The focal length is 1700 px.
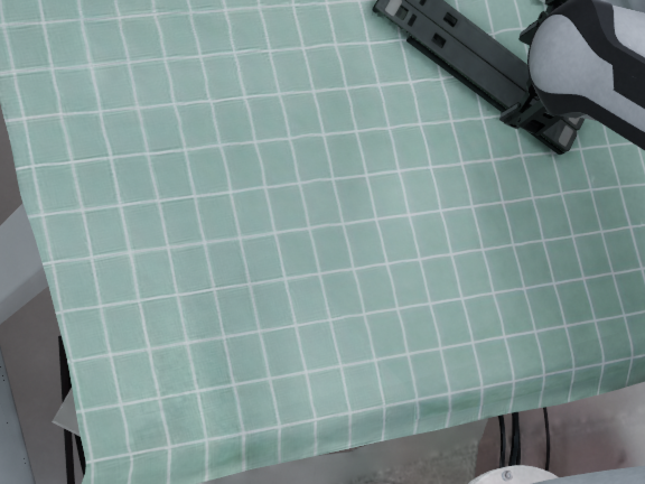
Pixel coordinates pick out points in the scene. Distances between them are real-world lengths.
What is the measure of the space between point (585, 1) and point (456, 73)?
1.486ft

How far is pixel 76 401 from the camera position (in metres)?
1.58

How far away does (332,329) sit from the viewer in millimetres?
1702

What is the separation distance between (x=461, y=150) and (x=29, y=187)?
0.47 m

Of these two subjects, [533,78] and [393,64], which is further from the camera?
[393,64]

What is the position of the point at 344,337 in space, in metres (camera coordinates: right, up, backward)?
(0.022, -0.096, -1.706)

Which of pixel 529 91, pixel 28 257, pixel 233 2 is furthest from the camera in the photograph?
pixel 28 257

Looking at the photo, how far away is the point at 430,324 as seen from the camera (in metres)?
1.75

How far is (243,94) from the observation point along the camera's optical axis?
172.5cm

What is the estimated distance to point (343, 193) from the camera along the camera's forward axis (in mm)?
1745

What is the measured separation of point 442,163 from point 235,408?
0.36 meters

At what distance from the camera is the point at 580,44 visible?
1357 millimetres

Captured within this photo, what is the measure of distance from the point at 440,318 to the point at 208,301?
25.4 cm

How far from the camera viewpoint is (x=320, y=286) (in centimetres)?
170.9

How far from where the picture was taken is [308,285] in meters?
1.70

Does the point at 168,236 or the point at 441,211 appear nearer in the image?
the point at 168,236

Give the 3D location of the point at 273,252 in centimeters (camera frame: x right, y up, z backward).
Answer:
(-4.8, -1.1, -169.6)

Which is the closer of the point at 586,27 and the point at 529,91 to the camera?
the point at 586,27

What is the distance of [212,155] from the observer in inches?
66.64

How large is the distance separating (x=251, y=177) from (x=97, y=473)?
0.34 metres

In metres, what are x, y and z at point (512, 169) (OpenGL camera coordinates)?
(0.205, 0.078, -1.838)

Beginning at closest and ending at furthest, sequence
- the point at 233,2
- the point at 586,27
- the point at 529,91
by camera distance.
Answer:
the point at 586,27 → the point at 529,91 → the point at 233,2

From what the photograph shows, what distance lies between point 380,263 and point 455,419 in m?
0.18
